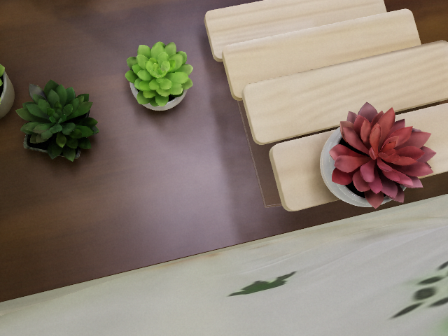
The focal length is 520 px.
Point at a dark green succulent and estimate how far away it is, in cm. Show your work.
Position in the image: (49, 127)
Edge pixels: (23, 107), (91, 135)
Apparent span = sqrt((91 - 23)^2 + (135 - 107)^2) = 74 px
True span: about 7.3 cm
Distance = focal length * true span / apparent span = 520 * 7.3 / 74 = 51.3 cm
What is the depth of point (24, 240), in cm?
54.5
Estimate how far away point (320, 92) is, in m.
0.451
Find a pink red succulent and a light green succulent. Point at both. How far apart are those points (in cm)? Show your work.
Pink red succulent: pixel (364, 169), depth: about 34.0 cm
Light green succulent: pixel (148, 80), depth: about 53.0 cm
Offset across the image: about 19.2 cm
Depth offset = 53.0 - 34.0 = 19.0 cm
Straight-line distance = sqrt(offset across the image^2 + depth offset^2) = sqrt(19.2^2 + 19.0^2) = 27.0 cm
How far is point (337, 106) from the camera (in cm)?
45.2
